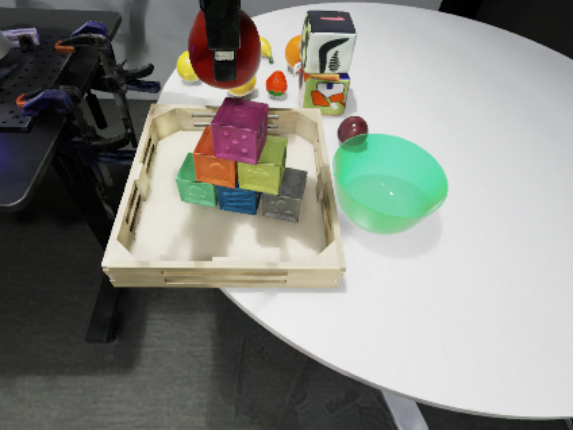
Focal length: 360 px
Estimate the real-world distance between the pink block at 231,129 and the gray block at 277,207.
~14.3 cm
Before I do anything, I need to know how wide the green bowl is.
~15.3 cm
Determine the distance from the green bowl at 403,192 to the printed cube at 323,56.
~25.4 cm
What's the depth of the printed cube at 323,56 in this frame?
~58.0 cm
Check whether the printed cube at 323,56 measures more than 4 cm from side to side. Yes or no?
yes
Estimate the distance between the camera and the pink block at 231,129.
~39.7 cm
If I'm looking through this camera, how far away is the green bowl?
~54.4 cm
